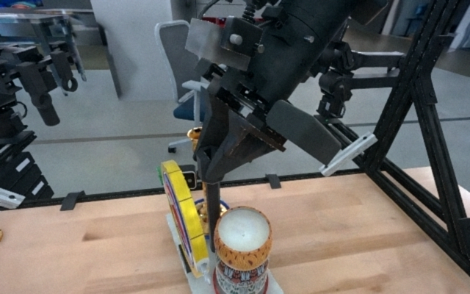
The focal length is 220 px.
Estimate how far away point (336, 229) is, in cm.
39.8
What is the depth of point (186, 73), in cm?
170.1
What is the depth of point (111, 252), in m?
0.352
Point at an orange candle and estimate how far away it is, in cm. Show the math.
Pixel: (245, 248)
Endpoints: (213, 238), (273, 238)
Apparent size = 273 - 213 = 60 px
Real size ≈ 6.0 cm
Distance from the camera = focal length · real size / apparent size = 220 · 6.0 / 60 = 22.0 cm
